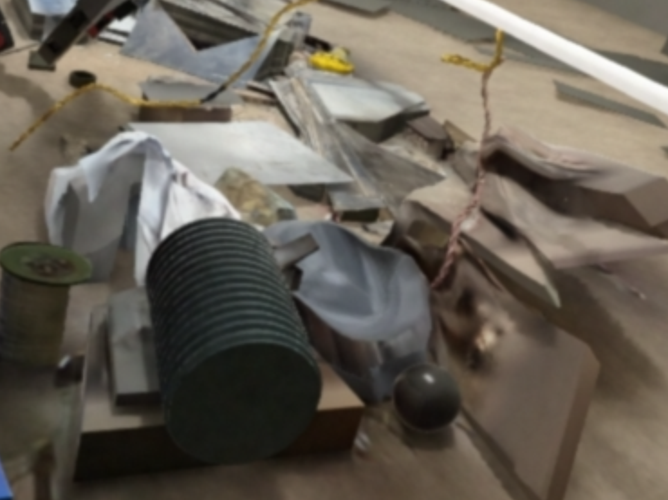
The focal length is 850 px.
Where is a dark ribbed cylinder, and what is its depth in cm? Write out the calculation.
Pixel: (212, 302)
Edges: (195, 220), (220, 465)
Span in the image = sqrt((220 - 195)^2 + (465 - 220)^2) = 246 px
Actual span: about 24.9 cm
Depth = focal length * actual span / span in the image = 850 * 24.9 / 246 = 86.0 cm
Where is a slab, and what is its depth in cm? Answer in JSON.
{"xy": [510, 204], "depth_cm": 115.0}
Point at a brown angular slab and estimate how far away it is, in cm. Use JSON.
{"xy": [495, 336], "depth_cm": 103.0}
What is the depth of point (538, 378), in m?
0.972
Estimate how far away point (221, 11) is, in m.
2.068
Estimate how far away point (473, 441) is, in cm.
97.6
